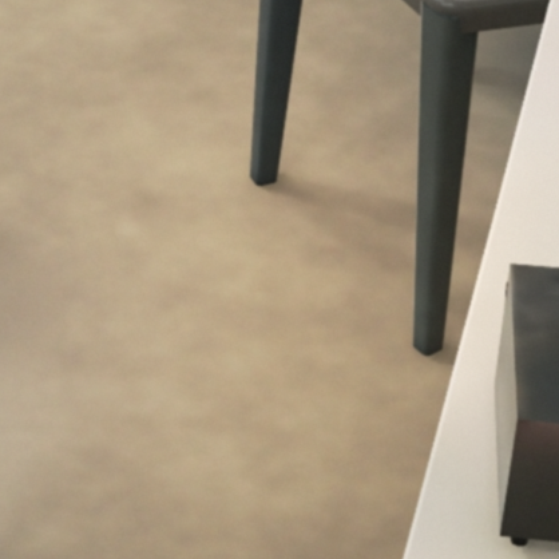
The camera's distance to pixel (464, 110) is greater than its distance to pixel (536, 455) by 1.22 m.
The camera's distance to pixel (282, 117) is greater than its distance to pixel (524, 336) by 1.51 m.
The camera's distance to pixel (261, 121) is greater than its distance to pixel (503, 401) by 1.46 m.
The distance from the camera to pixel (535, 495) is 2.29 m.
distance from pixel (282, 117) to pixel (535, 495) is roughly 1.58 m
